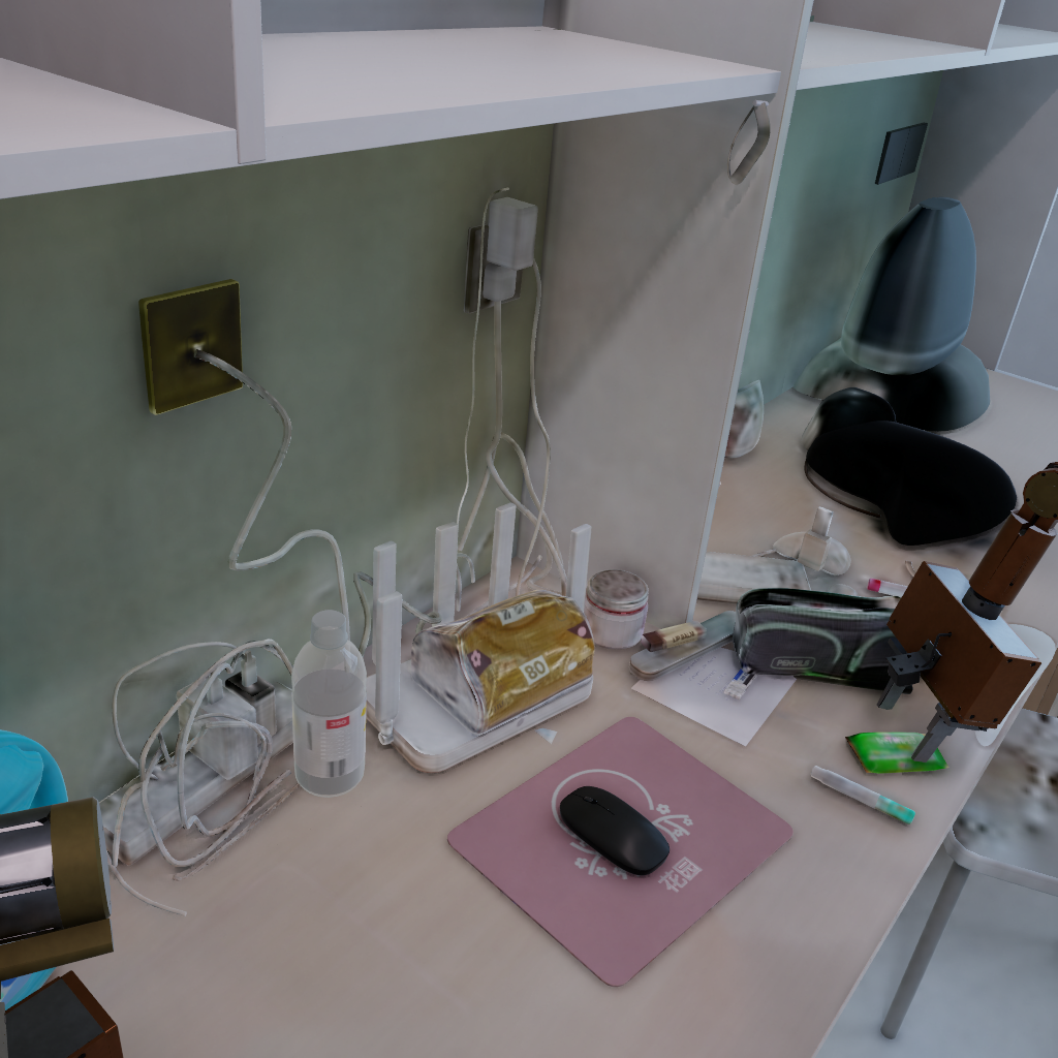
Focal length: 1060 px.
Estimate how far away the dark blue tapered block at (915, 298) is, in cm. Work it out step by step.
Physical size ≈ 31.8 cm
Edges: (887, 374), (953, 198)
Size in the image = √((953 - 887)² + (374 - 198)²) = 188 px
Distance from the camera = focal length × physical size / size in the image = 1060 × 31.8 / 188 = 179.3 cm
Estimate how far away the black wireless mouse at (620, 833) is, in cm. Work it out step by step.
Physical size ≈ 11.0 cm
Edges: (569, 794), (661, 865)
Size in the image = √((661 - 569)² + (865 - 794)²) = 116 px
Distance from the camera = focal length × physical size / size in the image = 1060 × 11.0 / 116 = 100.5 cm
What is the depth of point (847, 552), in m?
1.443
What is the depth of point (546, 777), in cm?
104.1
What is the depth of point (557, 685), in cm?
109.7
